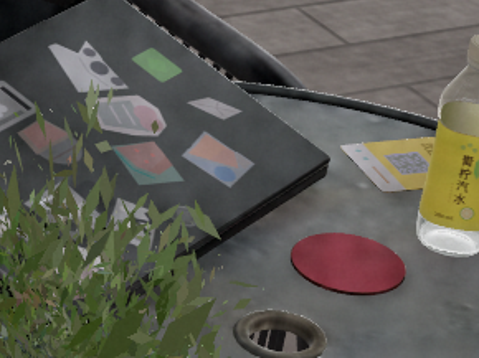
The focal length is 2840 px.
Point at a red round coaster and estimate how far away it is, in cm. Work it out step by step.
Pixel: (349, 276)
Endpoints: (290, 263), (404, 263)
Span in pixels = 404 - 290 = 114 px
Real span ≈ 8.9 cm
Distance from the camera = focal length × real span / span in pixels = 2840 × 8.9 / 114 = 221.7 cm
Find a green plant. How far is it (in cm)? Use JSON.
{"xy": [80, 342], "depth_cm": 163.4}
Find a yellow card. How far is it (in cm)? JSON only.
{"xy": [398, 167], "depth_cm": 227.0}
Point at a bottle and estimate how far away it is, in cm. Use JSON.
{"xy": [466, 132], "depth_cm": 210.4}
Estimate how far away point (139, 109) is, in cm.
215.9
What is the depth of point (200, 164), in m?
2.136
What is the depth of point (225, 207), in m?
2.107
